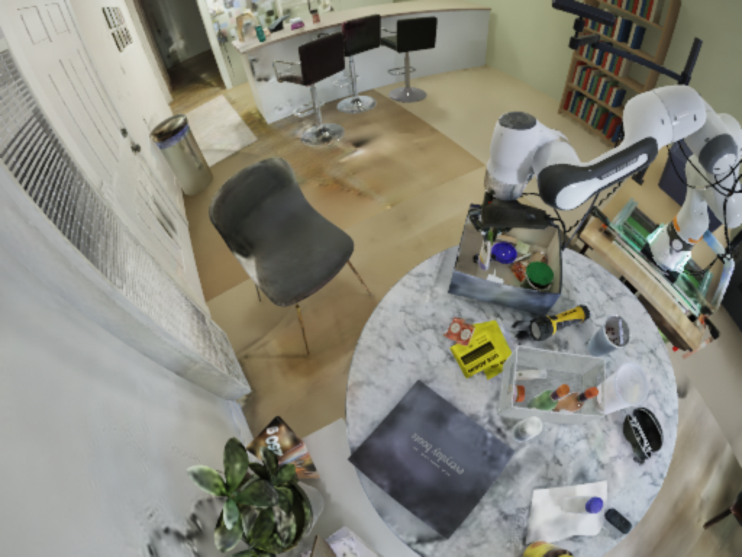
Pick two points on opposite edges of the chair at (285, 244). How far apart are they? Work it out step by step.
Real size ≈ 44.4 cm
Edges: (245, 270), (327, 219)
Apparent size = √((327 − 245)² + (270 − 219)²) = 97 px
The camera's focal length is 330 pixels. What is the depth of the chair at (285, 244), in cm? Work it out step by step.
Distance from the camera = focal length × real size ÷ apparent size = 330 × 44.4 ÷ 97 = 151.1 cm
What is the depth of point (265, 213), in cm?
145.1
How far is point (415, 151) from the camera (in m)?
2.485
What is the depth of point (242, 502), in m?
0.396
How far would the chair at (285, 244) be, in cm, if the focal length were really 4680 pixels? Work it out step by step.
Distance from the camera = focal length × real size ÷ apparent size = 4680 × 44.4 ÷ 97 = 2142.2 cm
